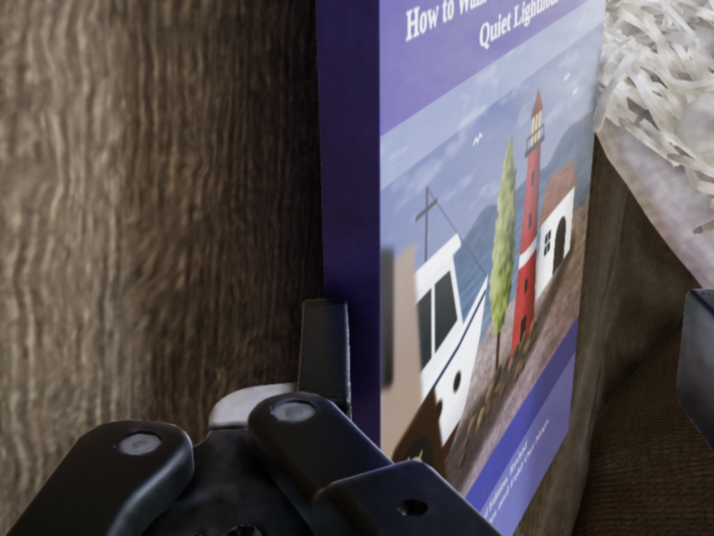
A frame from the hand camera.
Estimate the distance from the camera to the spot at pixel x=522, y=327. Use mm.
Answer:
About 254 mm from the camera.
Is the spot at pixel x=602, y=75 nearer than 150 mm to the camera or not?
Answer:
no
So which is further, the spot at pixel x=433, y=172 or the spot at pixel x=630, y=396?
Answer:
The spot at pixel x=630, y=396 is further away.
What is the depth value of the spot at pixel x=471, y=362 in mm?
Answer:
217 mm or so.
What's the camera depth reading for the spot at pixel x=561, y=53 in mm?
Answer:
Maybe 242 mm.
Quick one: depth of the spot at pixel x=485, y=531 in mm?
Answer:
I'd estimate 90 mm.
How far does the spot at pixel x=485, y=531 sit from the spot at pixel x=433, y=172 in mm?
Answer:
About 93 mm.
